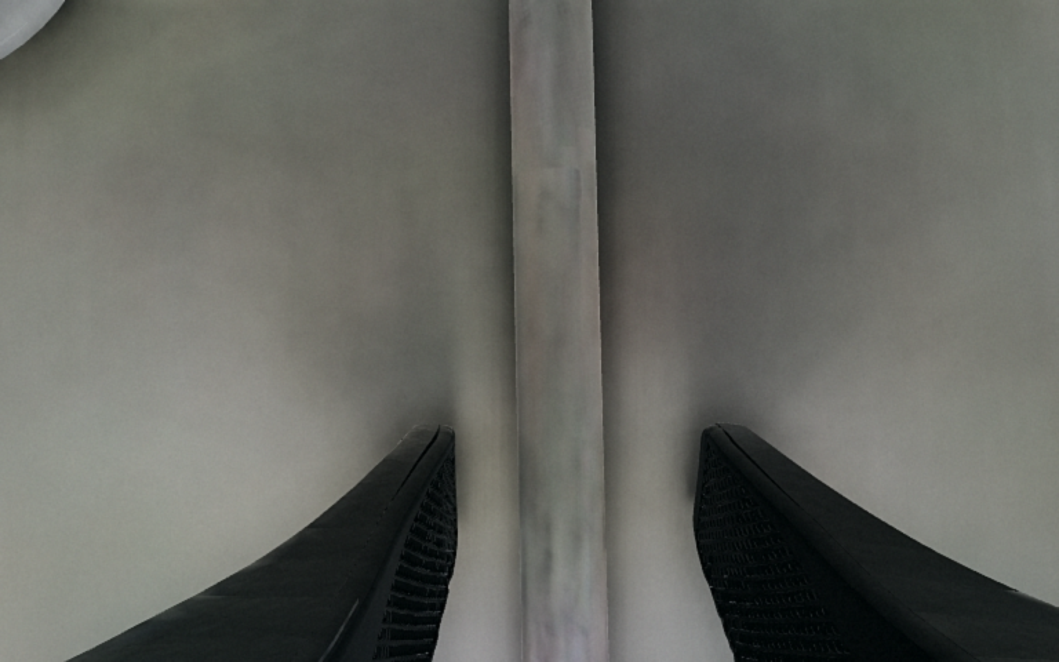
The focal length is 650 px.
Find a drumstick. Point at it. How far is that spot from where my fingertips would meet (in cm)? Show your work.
Where the fingertips would meet: at (578, 482), depth ≈ 10.8 cm
Drumstick: at (553, 188), depth ≈ 10.3 cm
Ahead = object depth − fingertip depth = 10.3 − 10.8 = -0.5 cm
Right of the fingertips ≈ -0.4 cm
Down from the fingertips ≈ -4.8 cm
Total distance = √(ahead² + right² + down²) = √((-0.5)² + (-0.4)² + (-4.8)²) = 4.8 cm
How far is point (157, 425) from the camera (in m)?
0.110
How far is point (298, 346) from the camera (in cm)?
11.3
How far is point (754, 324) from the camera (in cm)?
12.0
